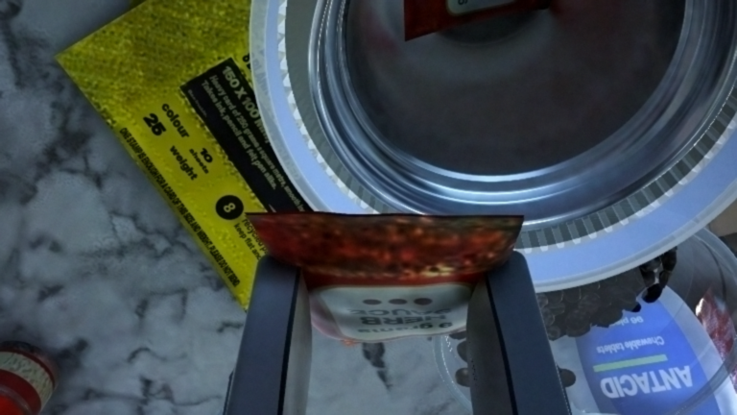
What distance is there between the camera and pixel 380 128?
18.4cm

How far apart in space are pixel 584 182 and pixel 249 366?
125 mm

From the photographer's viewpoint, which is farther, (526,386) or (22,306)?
(22,306)

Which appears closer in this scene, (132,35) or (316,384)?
(132,35)

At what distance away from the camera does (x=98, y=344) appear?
0.390 metres

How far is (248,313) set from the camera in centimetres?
8.7

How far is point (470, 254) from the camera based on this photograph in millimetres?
86

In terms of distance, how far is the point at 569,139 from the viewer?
190 millimetres

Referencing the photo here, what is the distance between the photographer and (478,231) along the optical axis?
8.2 cm

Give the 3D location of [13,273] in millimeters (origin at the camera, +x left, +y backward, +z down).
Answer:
(197, -368, 36)

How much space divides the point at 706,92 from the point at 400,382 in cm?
27.3

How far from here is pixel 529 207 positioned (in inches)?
6.99

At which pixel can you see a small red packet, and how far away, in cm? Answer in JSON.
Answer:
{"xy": [361, 258], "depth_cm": 8.8}

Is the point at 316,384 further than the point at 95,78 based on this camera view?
Yes

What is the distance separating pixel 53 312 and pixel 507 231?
1.190 feet

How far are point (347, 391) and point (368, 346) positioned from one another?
0.038 m

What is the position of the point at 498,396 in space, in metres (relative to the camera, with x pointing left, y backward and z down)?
(-0.016, -0.081, 0.023)

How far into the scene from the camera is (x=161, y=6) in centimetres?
27.7
